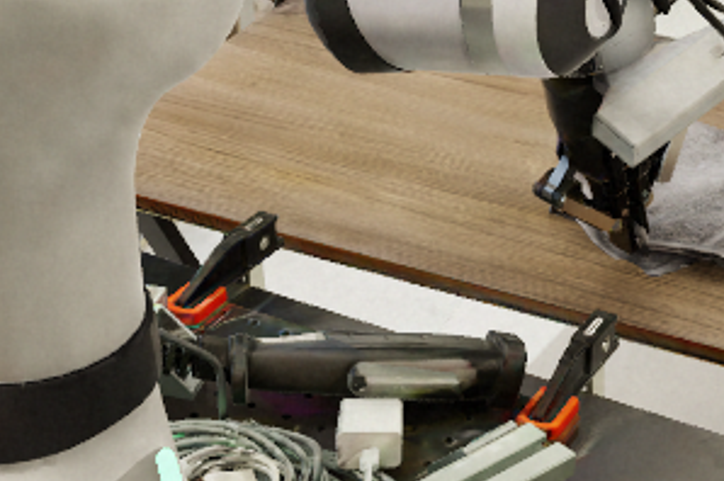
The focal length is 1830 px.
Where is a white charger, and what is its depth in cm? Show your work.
Location: (360, 428)
Endpoints: (338, 433), (402, 433)
Size in pixels = 402 − 338 = 64 px
Physical size ≈ 3.7 cm
Depth = focal length × physical size / size in pixels = 1830 × 3.7 / 64 = 105.8 cm
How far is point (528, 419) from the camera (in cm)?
111.3
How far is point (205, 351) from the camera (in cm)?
108.3
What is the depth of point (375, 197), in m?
1.386
